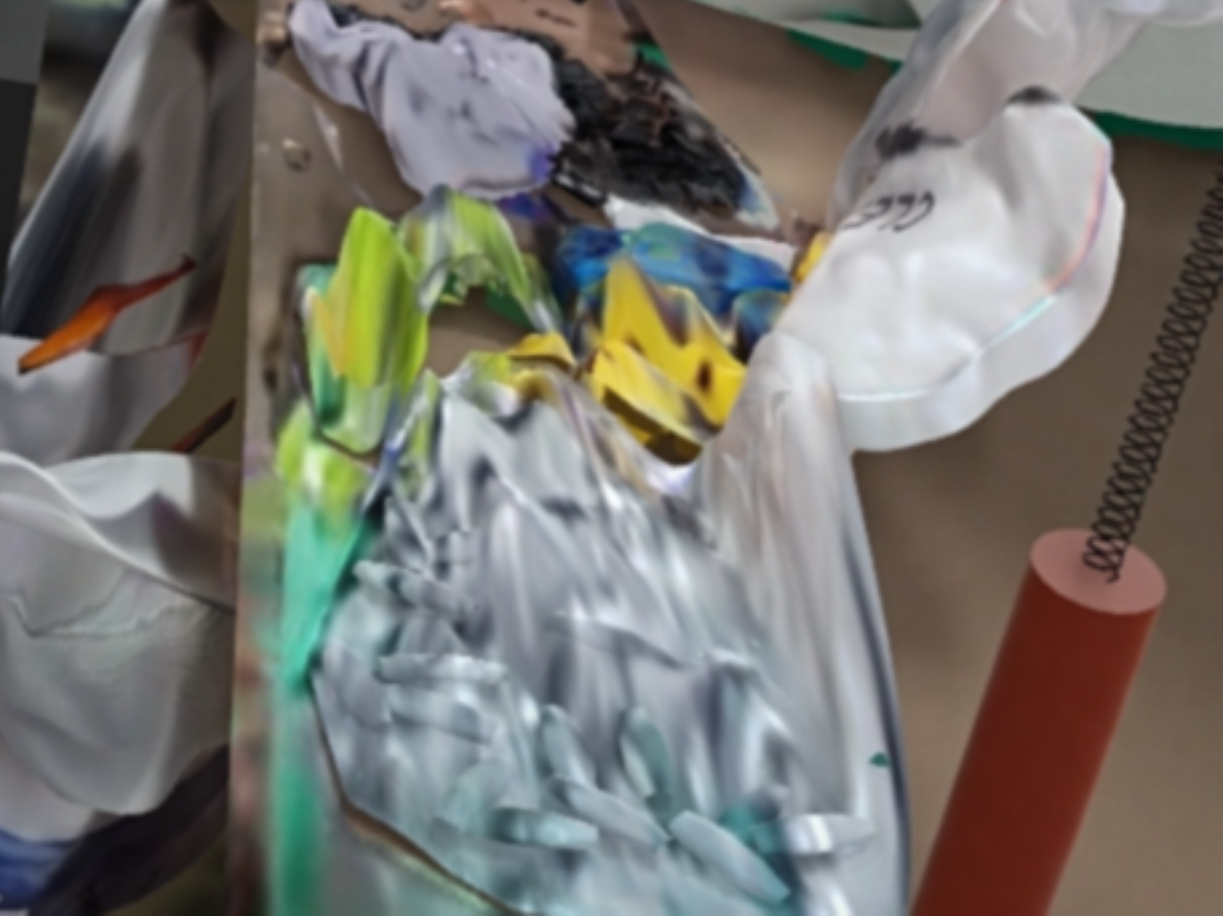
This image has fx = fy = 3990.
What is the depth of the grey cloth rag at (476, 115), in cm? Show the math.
Physical span: about 13.9 cm
Edges: (318, 86), (573, 133)
Apparent span = sqrt((573 - 318)^2 + (133 - 86)^2) = 259 px
Depth = focal length * physical span / apparent span = 3990 * 13.9 / 259 = 214.1 cm
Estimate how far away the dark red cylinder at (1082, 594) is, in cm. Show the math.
Physical span: about 4.1 cm
Edges: (1022, 574), (1155, 619)
Apparent span = sqrt((1155 - 1022)^2 + (619 - 574)^2) = 140 px
Depth = focal length * physical span / apparent span = 3990 * 4.1 / 140 = 116.8 cm
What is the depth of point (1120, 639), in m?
1.195
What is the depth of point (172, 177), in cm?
247.3
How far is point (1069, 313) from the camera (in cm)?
179.0
